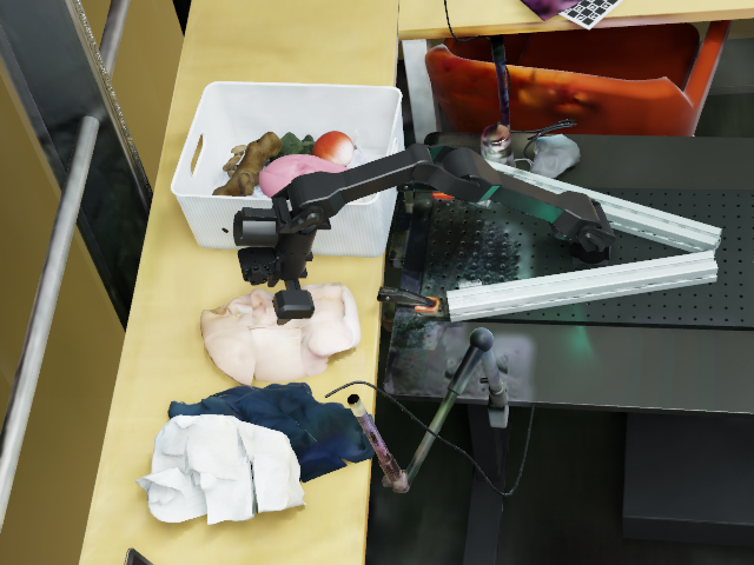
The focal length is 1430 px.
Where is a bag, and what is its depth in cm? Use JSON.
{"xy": [547, 154], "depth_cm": 262.5}
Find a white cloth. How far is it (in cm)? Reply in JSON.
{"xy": [182, 486], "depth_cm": 226.4}
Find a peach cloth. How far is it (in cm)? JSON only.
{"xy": [227, 331], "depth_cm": 246.5}
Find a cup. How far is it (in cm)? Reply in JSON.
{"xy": [496, 147], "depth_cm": 260.0}
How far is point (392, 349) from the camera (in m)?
2.447
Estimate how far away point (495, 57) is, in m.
2.574
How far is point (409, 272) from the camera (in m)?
2.547
